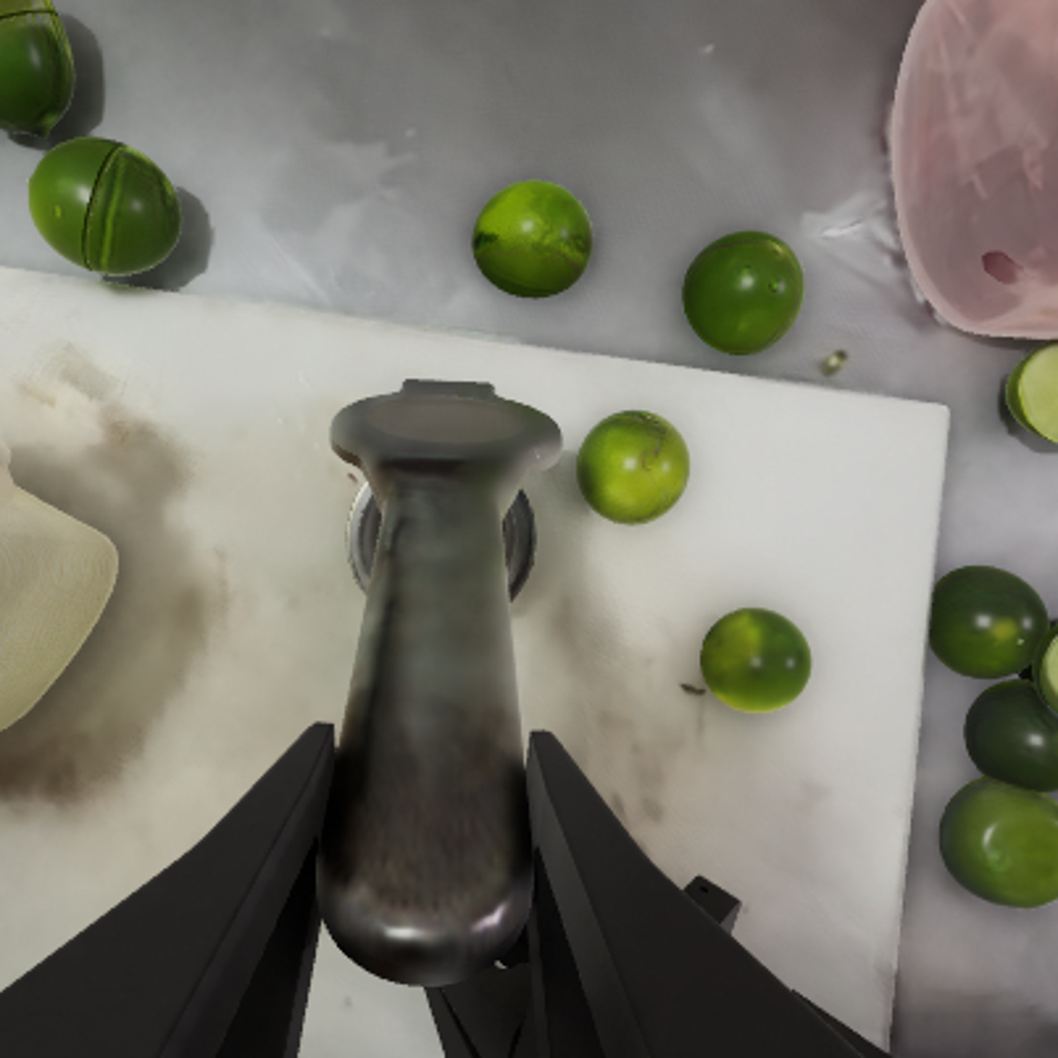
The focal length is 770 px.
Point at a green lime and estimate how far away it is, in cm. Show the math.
Pixel: (617, 482)
Edges: (632, 411), (632, 526)
Size in pixels = 526 − 411 = 115 px
True size ≈ 4.4 cm
Distance from the camera = focal length × true size / size in pixels = 770 × 4.4 / 115 = 29.5 cm
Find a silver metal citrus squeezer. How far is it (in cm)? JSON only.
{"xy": [419, 732], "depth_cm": 10.8}
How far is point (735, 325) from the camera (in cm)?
30.5
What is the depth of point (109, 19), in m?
0.332
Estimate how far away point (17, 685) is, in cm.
25.1
